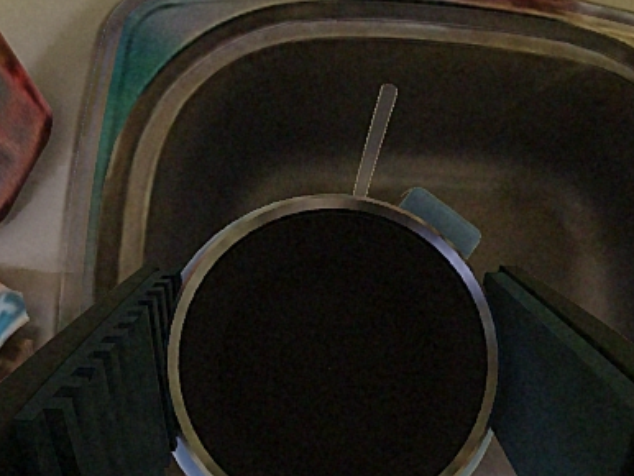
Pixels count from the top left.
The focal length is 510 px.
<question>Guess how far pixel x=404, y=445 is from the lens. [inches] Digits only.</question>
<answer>3.6</answer>
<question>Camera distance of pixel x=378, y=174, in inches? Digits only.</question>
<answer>16.0</answer>
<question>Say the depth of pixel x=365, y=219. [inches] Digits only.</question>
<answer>3.1</answer>
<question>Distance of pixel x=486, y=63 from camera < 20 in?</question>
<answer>Yes.</answer>
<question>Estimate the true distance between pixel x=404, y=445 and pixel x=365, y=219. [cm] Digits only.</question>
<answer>4.6</answer>
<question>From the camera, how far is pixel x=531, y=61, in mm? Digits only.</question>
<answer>287</answer>
